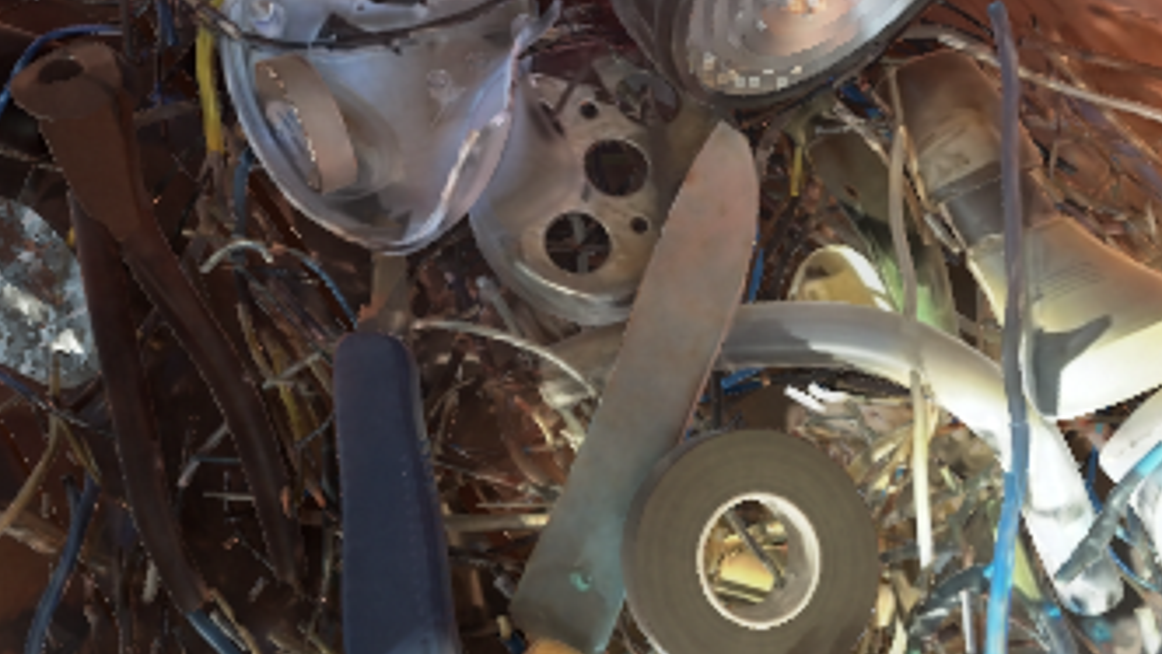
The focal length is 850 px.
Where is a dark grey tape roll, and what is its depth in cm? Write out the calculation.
Pixel: (778, 652)
Opposite edges: (661, 651), (844, 468)
Size in the image = √((844 − 661)² + (651 − 468)²) = 259 px
True size ≈ 7.3 cm
Distance = focal length × true size ÷ size in the image = 850 × 7.3 ÷ 259 = 24.0 cm
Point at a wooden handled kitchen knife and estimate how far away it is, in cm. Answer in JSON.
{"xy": [691, 278], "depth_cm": 27.2}
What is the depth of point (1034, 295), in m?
0.261
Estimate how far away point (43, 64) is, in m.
0.273
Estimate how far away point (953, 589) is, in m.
0.243
